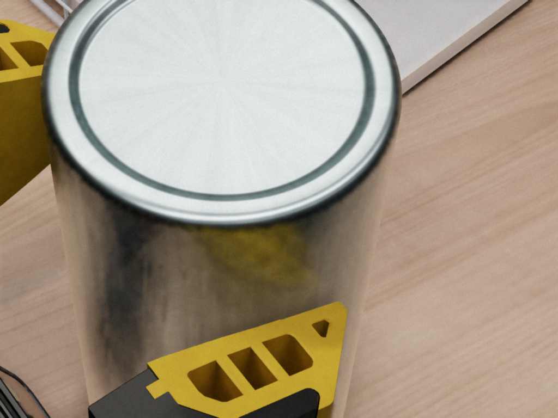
The point at [423, 342] sits 0.450 m from the camera.
From where the picture was taken, the point at [492, 196] is about 0.488 m away.
The vector from the point at [492, 196] to the point at [181, 107] has a length of 0.214 m.
The point at [149, 386] appears at a camera distance of 0.273 m.
Compared with the point at [335, 169], the point at [46, 361] is farther from the lens by 0.147 m.
The camera's distance to the point at [15, 81] comes out to 0.335 m.
The distance from the camera to the point at [181, 107] is 0.302 m.
The point at [335, 169] and the point at [149, 386] sit about 0.064 m from each other.
